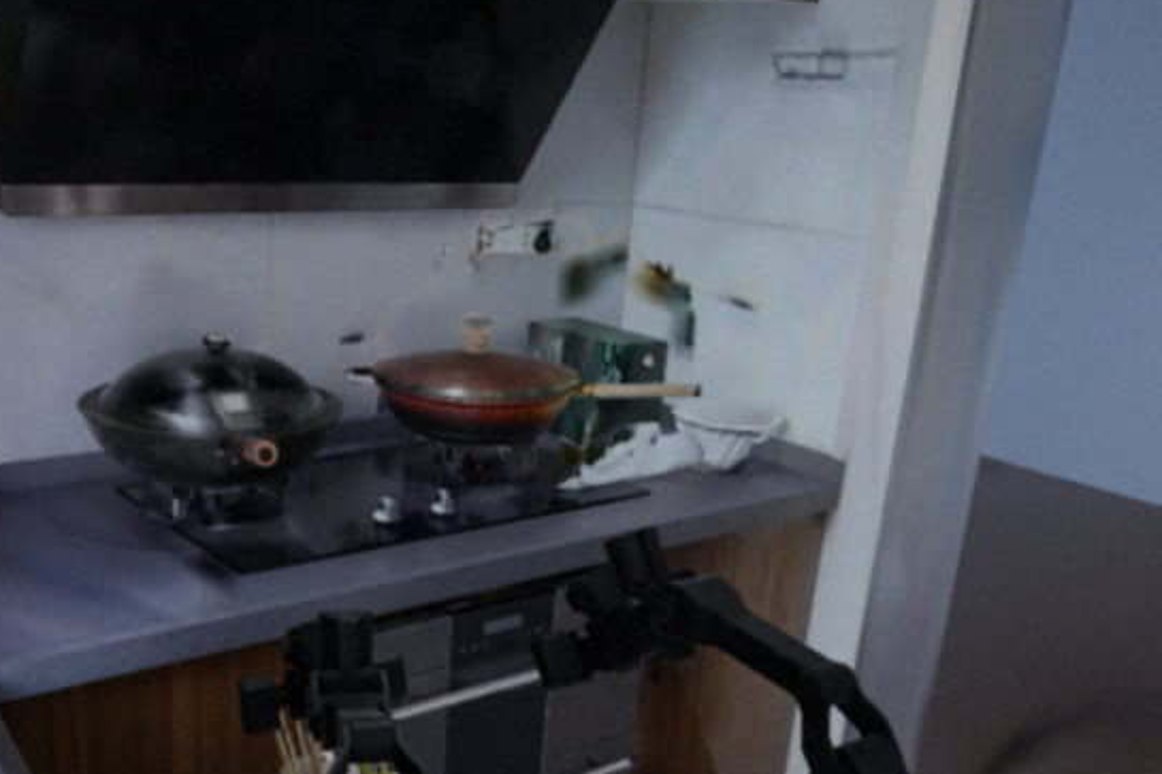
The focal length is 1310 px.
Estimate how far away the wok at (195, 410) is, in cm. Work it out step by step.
True size ≈ 29.0 cm
Opposite edges: (120, 373), (303, 464)
Size in pixels = √((303 − 120)² + (464 − 373)²) = 204 px
Distance from the camera = focal length × true size / size in pixels = 1310 × 29.0 / 204 = 186.2 cm
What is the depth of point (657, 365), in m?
2.390
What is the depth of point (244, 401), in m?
1.804
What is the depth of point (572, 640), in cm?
146.7
